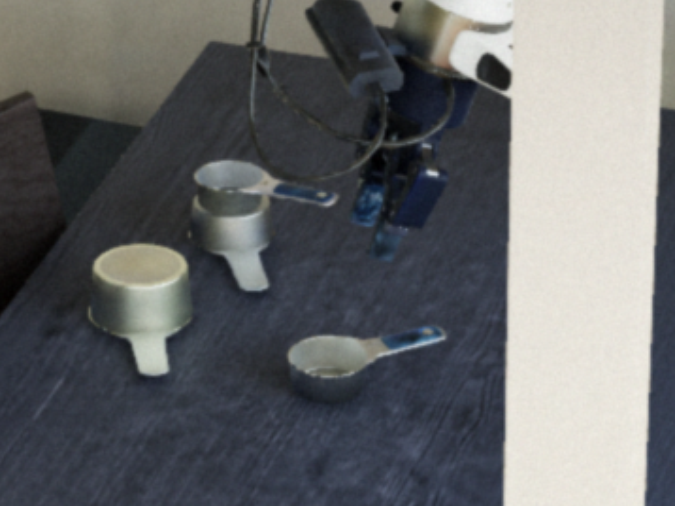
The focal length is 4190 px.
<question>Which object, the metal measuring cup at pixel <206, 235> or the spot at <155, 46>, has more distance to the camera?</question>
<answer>the spot at <155, 46></answer>
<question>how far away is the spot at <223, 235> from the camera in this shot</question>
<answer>around 3.59 m</answer>
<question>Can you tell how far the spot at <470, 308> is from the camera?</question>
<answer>around 3.53 m</answer>
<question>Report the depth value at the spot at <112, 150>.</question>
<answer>around 4.72 m</answer>
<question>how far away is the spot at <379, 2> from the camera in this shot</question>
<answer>around 4.70 m</answer>
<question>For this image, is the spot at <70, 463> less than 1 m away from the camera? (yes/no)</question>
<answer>no</answer>
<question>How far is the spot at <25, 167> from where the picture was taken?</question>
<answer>around 3.61 m</answer>
